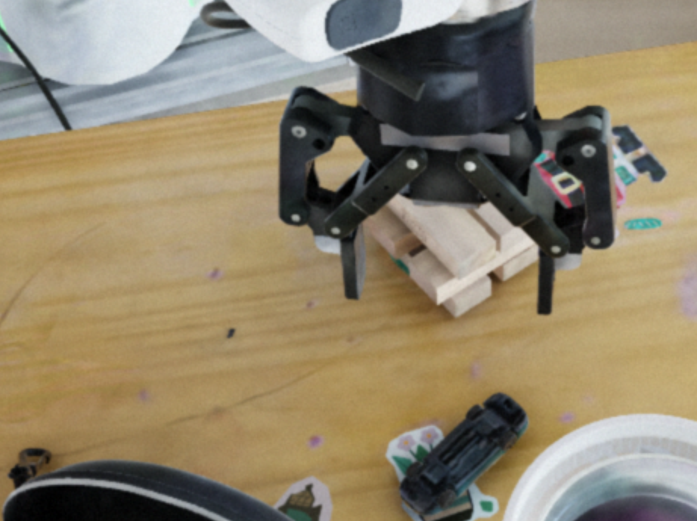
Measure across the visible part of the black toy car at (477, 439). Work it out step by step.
Real span ≈ 7.6 cm
Edge pixels: (408, 507), (516, 402)
Apparent span = sqrt((516 - 408)^2 + (507 - 402)^2) = 151 px
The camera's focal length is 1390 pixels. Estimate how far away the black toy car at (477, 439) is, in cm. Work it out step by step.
Distance from the camera = focal length * real span / apparent span = 1390 * 7.6 / 151 = 70.0 cm
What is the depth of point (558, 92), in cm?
83.7
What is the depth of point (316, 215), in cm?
63.6
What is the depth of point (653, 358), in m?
0.74
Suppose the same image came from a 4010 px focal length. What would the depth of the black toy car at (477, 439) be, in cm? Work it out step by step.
Distance from the camera = focal length * real span / apparent span = 4010 * 7.6 / 151 = 201.8 cm
